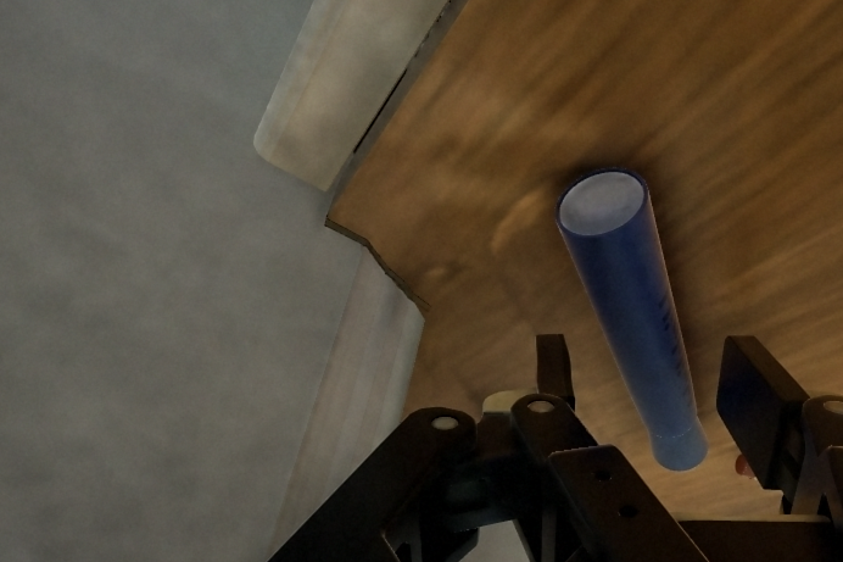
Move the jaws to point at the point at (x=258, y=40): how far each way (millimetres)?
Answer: Left 100mm, up 78mm.
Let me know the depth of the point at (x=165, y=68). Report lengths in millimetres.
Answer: 151mm.
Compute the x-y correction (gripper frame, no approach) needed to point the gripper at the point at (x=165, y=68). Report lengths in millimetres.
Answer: Left 115mm, up 71mm.
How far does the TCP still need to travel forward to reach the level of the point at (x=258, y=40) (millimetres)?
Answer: 31mm.
